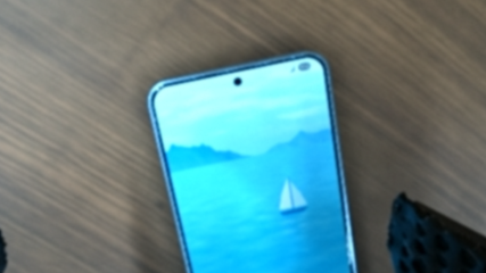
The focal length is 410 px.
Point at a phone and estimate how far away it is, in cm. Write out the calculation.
Position in the image: (262, 157)
Opposite edges: (179, 239), (347, 206)
Apparent size = sqrt((347 - 179)^2 + (239 - 206)^2) = 171 px
True size: about 7.0 cm
Distance = focal length * true size / apparent size = 410 * 7.0 / 171 = 16.8 cm
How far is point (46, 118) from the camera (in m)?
0.163
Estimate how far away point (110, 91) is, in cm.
16.3
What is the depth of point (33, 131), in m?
0.164
